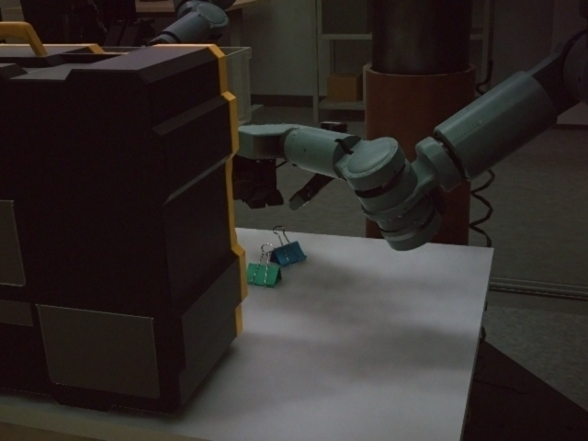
Q1. How far is the green binder clip at pixel x=257, y=278 away from the blue binder clip at pixel x=295, y=253? A rough figure will do.
A1. 3 inches

Q2. Can you measure point x=385, y=218 to point x=342, y=302? A rough figure will do.
A2. 7 inches

Q3. Could you check if the green binder clip at pixel x=257, y=278 is closer to the camera than 70 inches? Write 1 for yes and 0 for no.
A3. 1

Q4. How far is point x=543, y=364 located from point x=27, y=410? A rough figure will do.
A4. 61 inches

Q5. which one closer to camera, point x=27, y=410 or the blue binder clip at pixel x=295, y=253?
A5. Point x=27, y=410

Q6. What's the distance to point x=71, y=250 from the camera position? A rough figure will do.
A6. 25 inches

Q7. What margin of depth does point x=543, y=364 have over point x=385, y=218? A rough figure will do.
A7. 47 inches

Q8. Is point x=39, y=121 further back in the scene than point x=342, y=302? Write 1 for yes and 0 for no.
A8. 0

